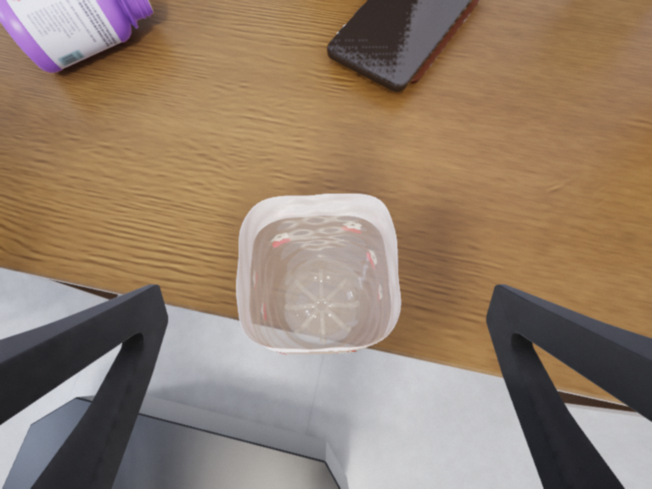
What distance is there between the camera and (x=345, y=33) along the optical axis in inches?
11.57

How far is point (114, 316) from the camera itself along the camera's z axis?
0.276ft

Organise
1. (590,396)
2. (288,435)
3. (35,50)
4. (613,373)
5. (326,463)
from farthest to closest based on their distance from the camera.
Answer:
(288,435) > (326,463) > (35,50) > (590,396) > (613,373)

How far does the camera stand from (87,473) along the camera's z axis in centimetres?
7.9

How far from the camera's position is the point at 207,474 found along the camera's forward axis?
636 mm

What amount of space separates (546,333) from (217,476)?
28.20 inches

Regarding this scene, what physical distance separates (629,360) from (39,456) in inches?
35.07

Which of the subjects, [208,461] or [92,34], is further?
[208,461]

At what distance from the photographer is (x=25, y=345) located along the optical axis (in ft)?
0.208

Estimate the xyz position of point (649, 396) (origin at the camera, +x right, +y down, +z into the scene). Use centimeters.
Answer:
(5.2, 2.4, 5.8)

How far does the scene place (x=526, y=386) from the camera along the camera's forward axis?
0.091m

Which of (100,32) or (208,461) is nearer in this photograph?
(100,32)

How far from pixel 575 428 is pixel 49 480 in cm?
11.9

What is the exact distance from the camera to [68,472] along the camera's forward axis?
79 mm

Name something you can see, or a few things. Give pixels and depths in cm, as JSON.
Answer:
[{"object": "clear plastic cup", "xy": [289, 258], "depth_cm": 21.9}]

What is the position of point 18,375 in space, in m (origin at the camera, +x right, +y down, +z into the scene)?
(-0.051, 0.022, 0.060)

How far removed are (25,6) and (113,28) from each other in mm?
53

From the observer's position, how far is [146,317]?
9.9 cm
